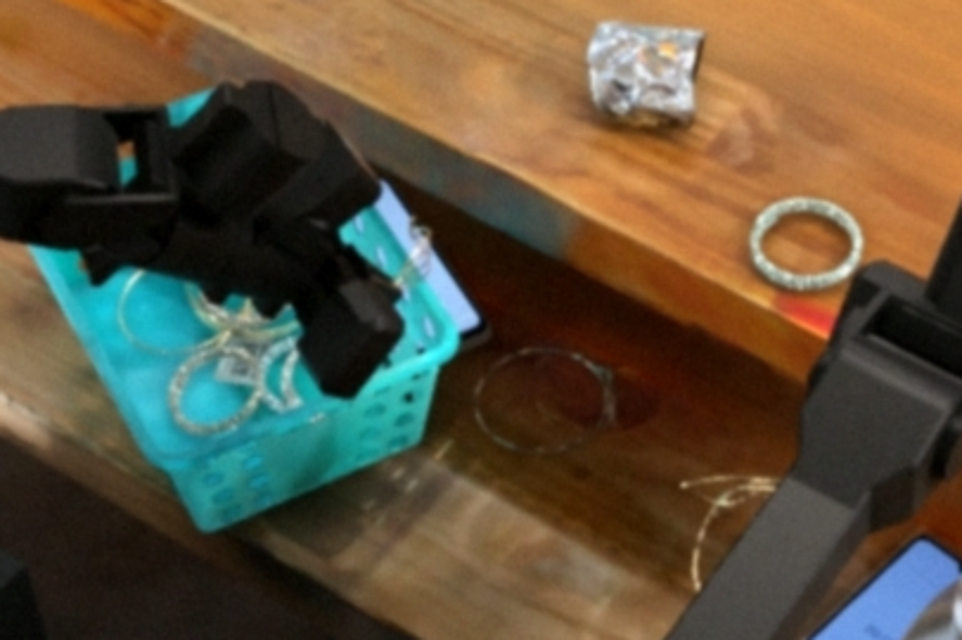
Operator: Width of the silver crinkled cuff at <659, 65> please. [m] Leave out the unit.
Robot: 0.07
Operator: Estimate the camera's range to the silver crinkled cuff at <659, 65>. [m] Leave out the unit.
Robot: 1.61
